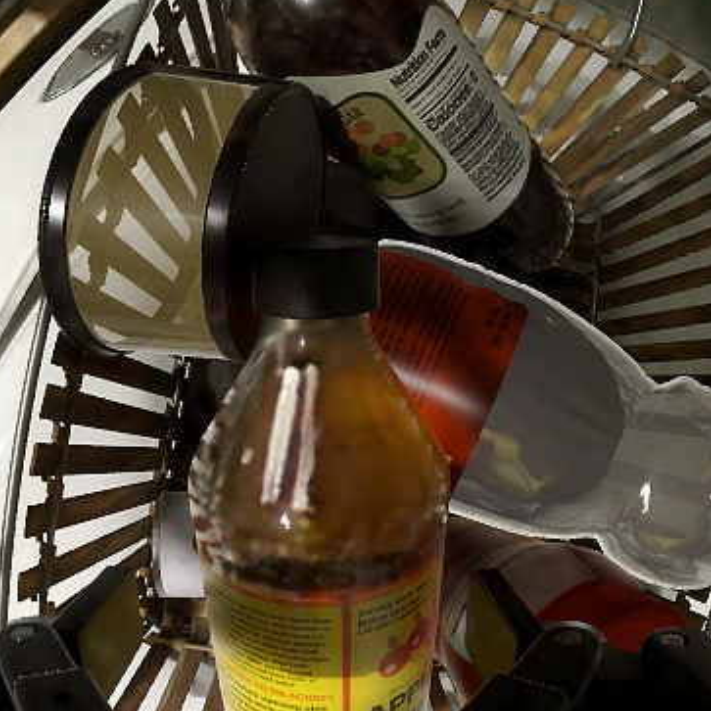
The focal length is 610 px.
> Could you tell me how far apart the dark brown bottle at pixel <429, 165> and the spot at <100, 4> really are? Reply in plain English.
It comes to 1.282 m.
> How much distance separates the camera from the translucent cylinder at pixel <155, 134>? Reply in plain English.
0.134 m from the camera.
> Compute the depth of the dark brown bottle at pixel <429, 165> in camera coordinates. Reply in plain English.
I'd estimate 0.191 m.
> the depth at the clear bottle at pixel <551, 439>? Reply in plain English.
That's 0.175 m.
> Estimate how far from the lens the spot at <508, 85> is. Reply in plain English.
Approximately 0.233 m.
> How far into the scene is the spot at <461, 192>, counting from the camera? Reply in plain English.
About 0.201 m.
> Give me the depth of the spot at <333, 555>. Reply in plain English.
0.129 m or so.
